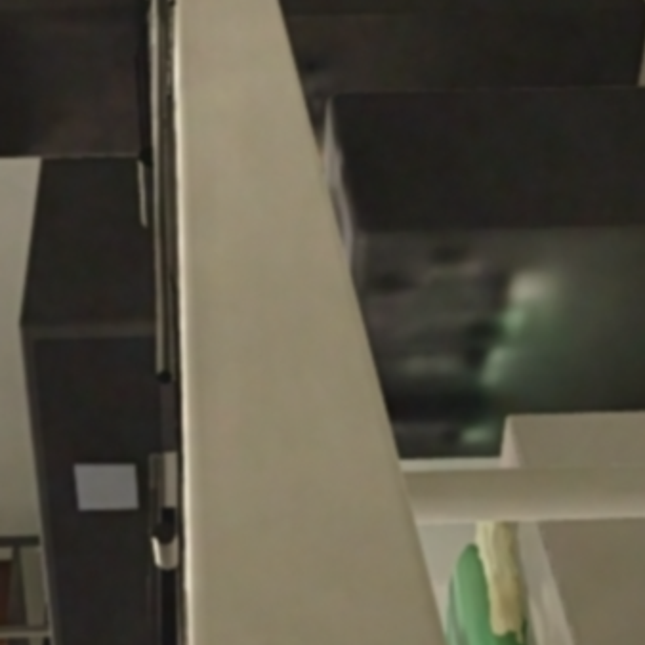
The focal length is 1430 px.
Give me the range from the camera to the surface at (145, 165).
Approximately 27.7 centimetres.
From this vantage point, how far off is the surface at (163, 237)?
Approximately 19.5 centimetres.
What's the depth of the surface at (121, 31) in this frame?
Approximately 51.2 centimetres.
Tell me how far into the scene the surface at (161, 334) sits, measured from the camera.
Approximately 17.3 centimetres.
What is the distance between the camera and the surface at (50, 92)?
Approximately 52.6 centimetres.
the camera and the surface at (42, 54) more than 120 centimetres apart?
No.
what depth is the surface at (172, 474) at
Approximately 75.4 centimetres.
